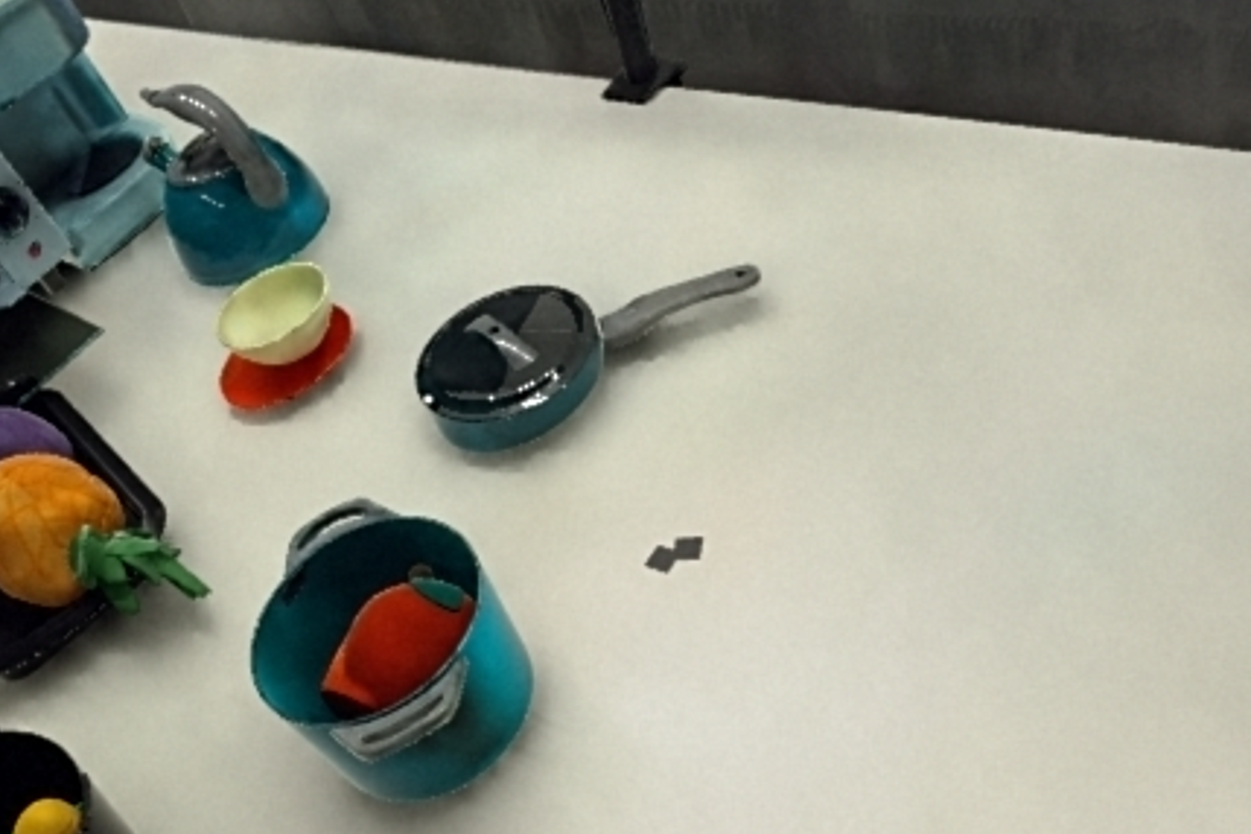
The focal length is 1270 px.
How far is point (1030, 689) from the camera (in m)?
0.53
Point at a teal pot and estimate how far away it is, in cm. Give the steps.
Position in the image: (377, 543)
Edge pixels: (289, 550), (505, 748)
Size in the image = √((505 − 289)² + (748 − 550)²) = 293 px
True size ≈ 14.1 cm
Distance from the camera = focal length × true size ÷ size in the image = 1270 × 14.1 ÷ 293 = 61.1 cm
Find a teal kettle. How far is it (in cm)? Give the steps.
Position in the image: (211, 246)
Edge pixels: (163, 191), (308, 163)
Size in the image = √((308 − 163)² + (191 − 163)²) = 148 px
True size ≈ 10.8 cm
Distance from the camera = focal length × true size ÷ size in the image = 1270 × 10.8 ÷ 148 = 92.7 cm
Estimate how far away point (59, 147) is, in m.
1.07
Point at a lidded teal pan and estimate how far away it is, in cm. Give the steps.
Position in the image: (543, 328)
Edge pixels: (420, 397), (591, 311)
Size in the image = √((591 − 420)² + (397 − 311)²) = 191 px
True size ≈ 11.2 cm
Distance from the camera = focal length × true size ÷ size in the image = 1270 × 11.2 ÷ 191 = 74.5 cm
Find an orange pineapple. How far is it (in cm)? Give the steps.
Position in the image: (33, 552)
Edge pixels: (47, 606), (101, 483)
Size in the image = √((101 − 47)² + (606 − 483)²) = 134 px
True size ≈ 7.9 cm
Distance from the camera = focal length × true size ÷ size in the image = 1270 × 7.9 ÷ 134 = 74.9 cm
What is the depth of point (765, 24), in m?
1.44
